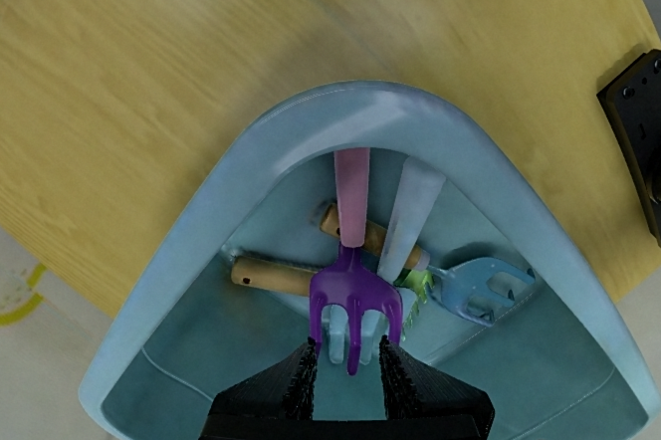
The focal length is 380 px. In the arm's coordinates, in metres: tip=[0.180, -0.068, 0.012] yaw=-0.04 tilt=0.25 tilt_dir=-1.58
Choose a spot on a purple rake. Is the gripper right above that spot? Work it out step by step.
Purple rake: at (349, 292)
Spot straight below the gripper: (345, 234)
Offset right in the picture ≈ 0.004 m
Offset up in the picture ≈ -0.053 m
Picture right, in the arm's axes = (cos(yaw), sin(yaw)) = (cos(-0.04), sin(-0.04)) = (0.999, -0.040)
Picture up, in the arm's axes = (-sin(yaw), cos(yaw)) = (0.040, 0.999)
Move = offset right × picture right + offset up × picture up = 0.004 × (0.999, -0.040) + (-0.053) × (0.040, 0.999) = (0.002, -0.053) m
Goal = tip + move = (0.180, -0.068) + (0.002, -0.053) = (0.182, -0.121) m
Length of the move = √(0.002² + (-0.053)²) = 0.053 m
Lined up (within 0.02 m)? 0.053 ≥ 0.02, so no
